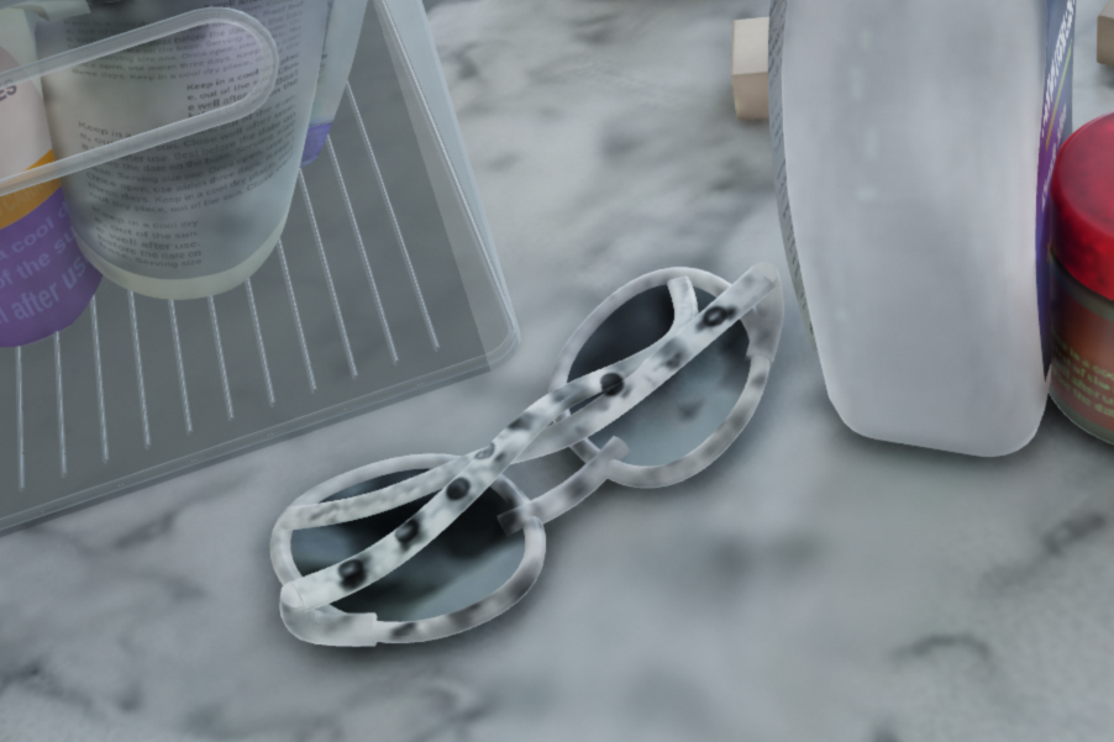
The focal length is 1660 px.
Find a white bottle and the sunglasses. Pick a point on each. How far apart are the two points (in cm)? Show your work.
White bottle: at (945, 241), depth ≈ 28.5 cm
Sunglasses: at (408, 579), depth ≈ 32.7 cm
Difference across the image ≈ 11.7 cm
Depth difference = 32.7 − 28.5 = 4.2 cm
Straight-line distance = √(difference across the image² + depth difference²) = √(11.7² + 4.2²) = 12.4 cm
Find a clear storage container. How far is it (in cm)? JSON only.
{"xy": [45, 373], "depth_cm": 34.4}
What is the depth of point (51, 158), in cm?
37.0
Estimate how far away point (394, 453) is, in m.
0.362
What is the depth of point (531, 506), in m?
0.335
